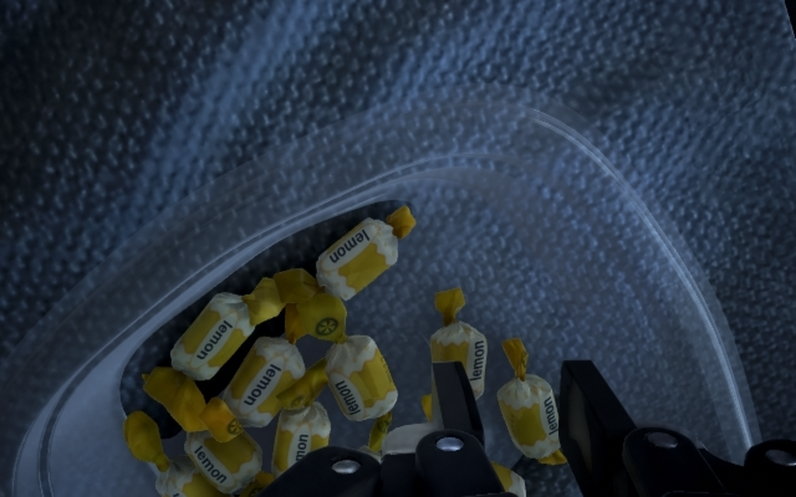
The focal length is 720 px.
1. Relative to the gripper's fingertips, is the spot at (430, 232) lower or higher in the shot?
Higher
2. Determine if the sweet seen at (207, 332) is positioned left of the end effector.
Yes
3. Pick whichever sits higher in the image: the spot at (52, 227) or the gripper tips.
The spot at (52, 227)
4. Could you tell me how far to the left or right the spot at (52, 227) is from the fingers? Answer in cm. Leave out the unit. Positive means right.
-11.7
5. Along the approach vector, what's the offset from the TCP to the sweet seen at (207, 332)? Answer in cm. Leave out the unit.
3.0
